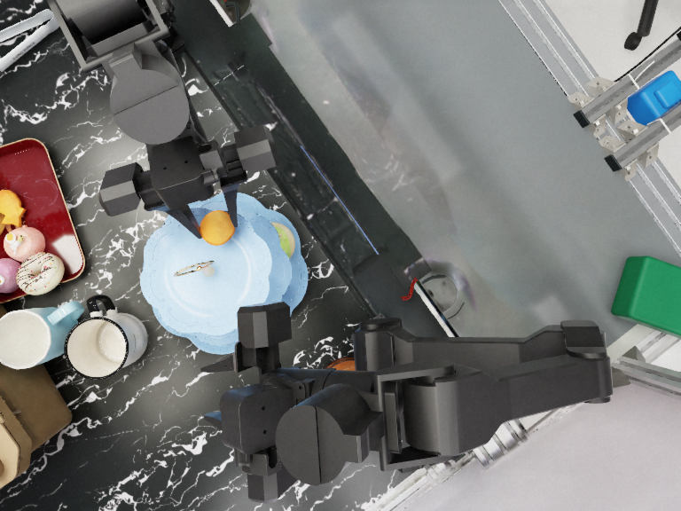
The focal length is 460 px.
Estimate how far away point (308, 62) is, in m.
0.799
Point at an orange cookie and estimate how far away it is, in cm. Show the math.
Pixel: (213, 234)
Edges: (210, 212), (222, 243)
Span in pixels = sqrt((222 - 210)^2 + (243 - 212)^2) = 33 px
Actual span ≈ 4.1 cm
Depth = focal length * actual span / span in pixels = 460 * 4.1 / 33 = 57.2 cm
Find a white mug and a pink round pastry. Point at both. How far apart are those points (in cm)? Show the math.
White mug: at (93, 358), depth ≈ 72.2 cm
Pink round pastry: at (28, 242), depth ≈ 72.6 cm
Offset across the image ≈ 20.9 cm
Depth offset = 72.6 - 72.2 = 0.4 cm
Distance = sqrt(offset across the image^2 + depth offset^2) = sqrt(20.9^2 + 0.4^2) = 20.9 cm
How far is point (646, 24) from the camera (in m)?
1.544
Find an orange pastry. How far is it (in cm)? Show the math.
Pixel: (11, 207)
Edges: (13, 192), (13, 224)
Span in pixels = 224 - 192 = 32 px
Actual span ≈ 5.1 cm
Depth = focal length * actual span / span in pixels = 460 * 5.1 / 32 = 73.3 cm
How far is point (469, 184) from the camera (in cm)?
81.1
